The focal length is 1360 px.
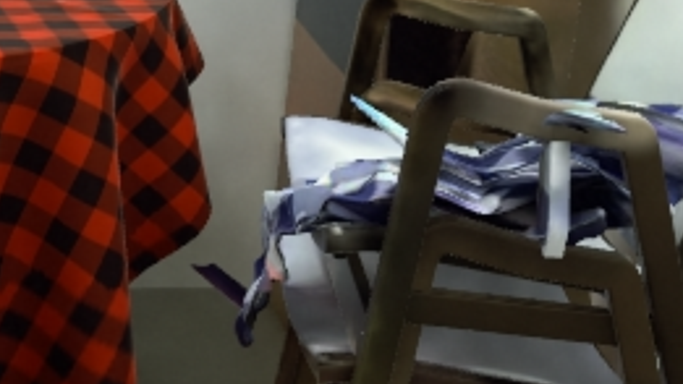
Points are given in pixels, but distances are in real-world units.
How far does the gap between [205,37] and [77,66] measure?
0.93m

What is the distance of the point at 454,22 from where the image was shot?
6.349ft

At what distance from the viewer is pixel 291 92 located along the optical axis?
2613 mm

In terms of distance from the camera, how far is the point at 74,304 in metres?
1.76

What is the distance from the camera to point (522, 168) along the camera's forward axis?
5.237 feet

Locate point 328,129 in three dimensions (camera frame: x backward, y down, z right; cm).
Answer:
(-189.6, -8.7, -1.9)

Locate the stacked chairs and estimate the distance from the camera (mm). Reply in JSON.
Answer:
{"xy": [508, 359], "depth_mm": 1755}

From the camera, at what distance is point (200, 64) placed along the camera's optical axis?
2.15 m

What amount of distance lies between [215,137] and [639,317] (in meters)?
1.27

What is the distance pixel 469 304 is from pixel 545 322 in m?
0.09

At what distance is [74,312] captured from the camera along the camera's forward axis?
175.9 centimetres

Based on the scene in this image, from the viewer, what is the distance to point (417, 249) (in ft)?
4.91

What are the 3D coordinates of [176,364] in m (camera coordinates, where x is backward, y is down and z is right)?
(-2.465, 0.314, -0.300)

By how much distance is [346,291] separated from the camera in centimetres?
170.2
